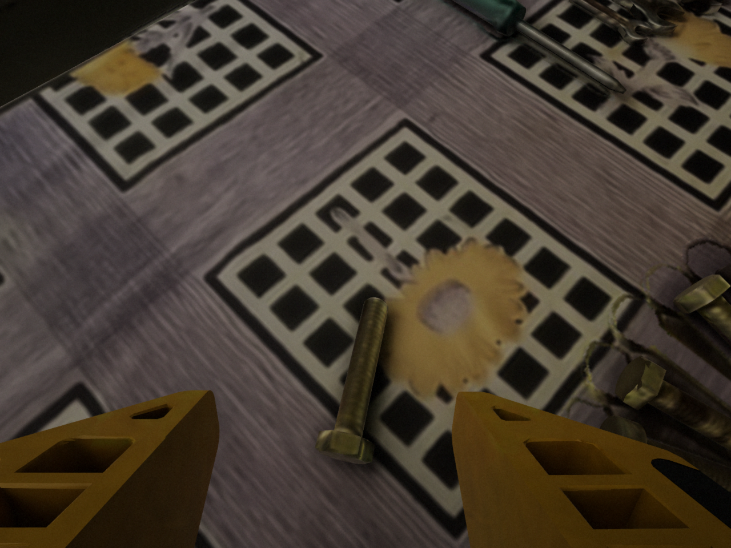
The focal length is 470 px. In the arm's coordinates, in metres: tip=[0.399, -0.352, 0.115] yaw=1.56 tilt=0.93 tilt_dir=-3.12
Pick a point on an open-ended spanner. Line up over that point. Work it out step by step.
Open-ended spanner: pixel (601, 9)
Spot straight below the gripper: (345, 436)
Gap right in the image ≈ 0.133 m
Gap up in the image ≈ 0.215 m
Image right, in the arm's axes = (cos(yaw), sin(yaw)) = (cos(1.56), sin(1.56)) = (0.011, 1.000)
Image up, in the arm's axes = (-sin(yaw), cos(yaw)) = (-1.000, 0.011)
Move = gap right × image right + gap up × image up = 0.133 × (0.011, 1.000) + 0.215 × (-1.000, 0.011) = (-0.214, 0.135) m
Target = tip + move = (0.399, -0.352) + (-0.214, 0.135) = (0.185, -0.217) m
Length of the move = √((-0.214)² + 0.135²) = 0.253 m
Already lined up (within 0.02 m)? 0.253 ≥ 0.02, so no
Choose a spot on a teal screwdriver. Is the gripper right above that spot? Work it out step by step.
Teal screwdriver: pixel (505, 11)
Spot straight below the gripper: (345, 436)
Gap right in the image ≈ 0.077 m
Gap up in the image ≈ 0.200 m
Image right, in the arm's axes = (cos(yaw), sin(yaw)) = (cos(1.56), sin(1.56)) = (0.011, 1.000)
Image up, in the arm's axes = (-sin(yaw), cos(yaw)) = (-1.000, 0.011)
Move = gap right × image right + gap up × image up = 0.077 × (0.011, 1.000) + 0.200 × (-1.000, 0.011) = (-0.199, 0.079) m
Target = tip + move = (0.399, -0.352) + (-0.199, 0.079) = (0.200, -0.273) m
Length of the move = √((-0.199)² + 0.079²) = 0.214 m
Lined up (within 0.02 m)? 0.214 ≥ 0.02, so no
